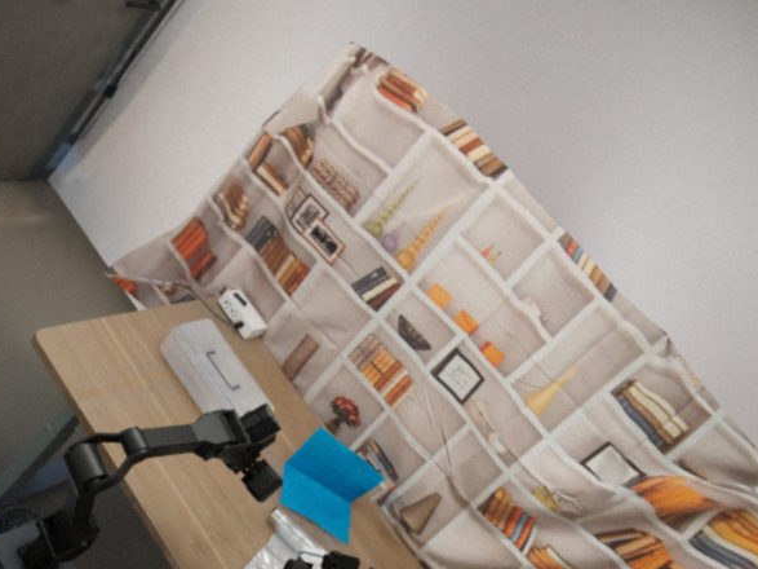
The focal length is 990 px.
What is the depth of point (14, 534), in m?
1.852
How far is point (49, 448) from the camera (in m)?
2.773
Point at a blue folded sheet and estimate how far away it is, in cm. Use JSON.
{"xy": [328, 488], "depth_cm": 253.6}
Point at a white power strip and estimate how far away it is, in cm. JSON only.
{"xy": [248, 321], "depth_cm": 271.0}
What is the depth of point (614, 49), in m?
2.817
